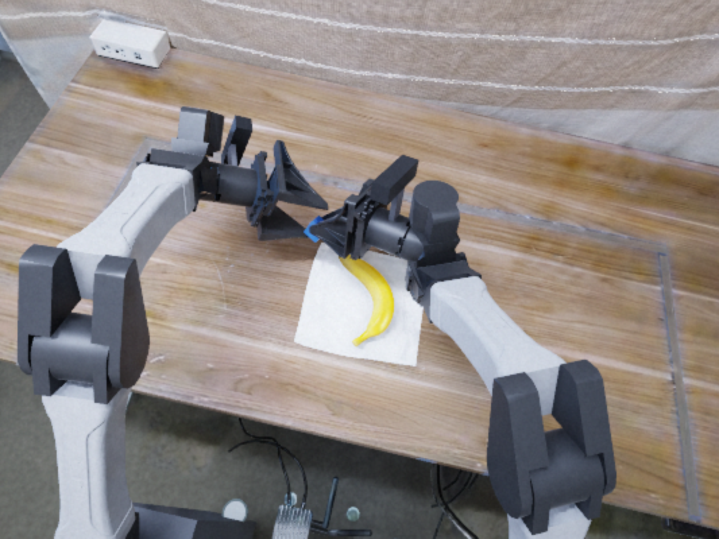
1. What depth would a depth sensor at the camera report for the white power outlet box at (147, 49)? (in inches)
39.7
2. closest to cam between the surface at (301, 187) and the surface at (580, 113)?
surface at (301, 187)
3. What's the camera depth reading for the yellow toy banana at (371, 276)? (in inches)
32.3
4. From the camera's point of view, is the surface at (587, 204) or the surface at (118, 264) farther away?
surface at (587, 204)
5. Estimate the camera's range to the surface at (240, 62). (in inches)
42.6
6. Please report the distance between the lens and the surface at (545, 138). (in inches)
41.8
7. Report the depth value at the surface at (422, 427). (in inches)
29.5
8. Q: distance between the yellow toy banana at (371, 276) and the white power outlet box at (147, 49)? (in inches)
27.3
